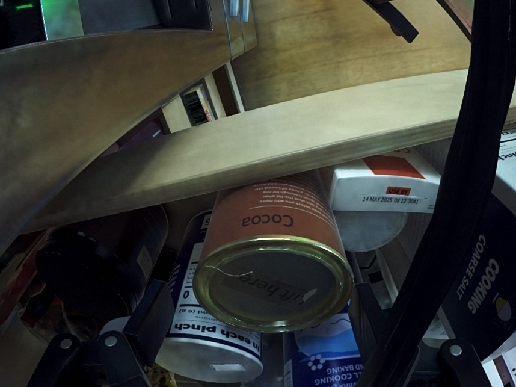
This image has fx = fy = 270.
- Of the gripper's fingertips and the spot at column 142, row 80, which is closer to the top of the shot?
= the spot at column 142, row 80
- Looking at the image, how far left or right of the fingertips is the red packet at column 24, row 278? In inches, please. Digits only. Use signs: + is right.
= -8.8
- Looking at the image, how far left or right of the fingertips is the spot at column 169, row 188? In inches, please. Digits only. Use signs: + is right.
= -2.0
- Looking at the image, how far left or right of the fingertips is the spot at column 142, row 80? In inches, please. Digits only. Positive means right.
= -2.9
